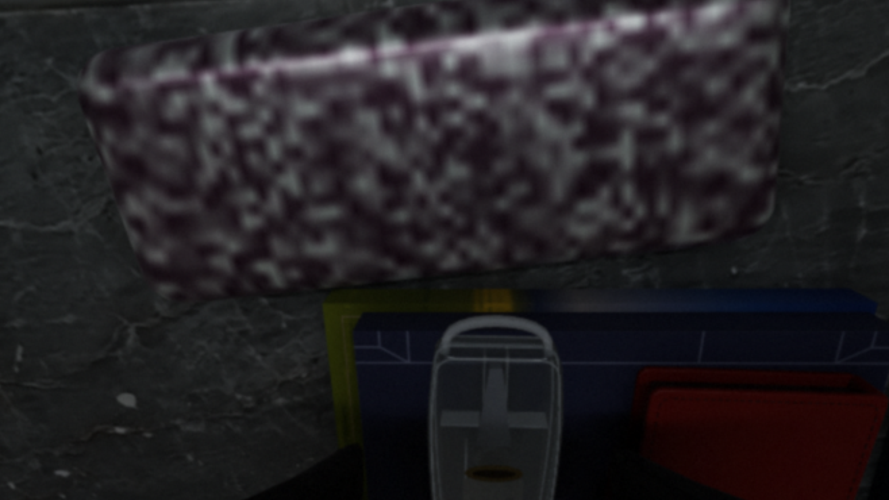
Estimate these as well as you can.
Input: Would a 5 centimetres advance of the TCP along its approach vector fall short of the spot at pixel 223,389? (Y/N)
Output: Y
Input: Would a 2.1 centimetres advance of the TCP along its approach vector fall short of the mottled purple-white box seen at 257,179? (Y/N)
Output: N
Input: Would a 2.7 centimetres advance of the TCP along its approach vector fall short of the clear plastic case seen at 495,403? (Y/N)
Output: N
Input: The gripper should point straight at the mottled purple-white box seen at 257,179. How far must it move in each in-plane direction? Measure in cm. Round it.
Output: left 6 centimetres, then up 8 centimetres
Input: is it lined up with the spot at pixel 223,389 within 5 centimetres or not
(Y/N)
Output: N
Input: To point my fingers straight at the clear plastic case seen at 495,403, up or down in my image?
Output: up
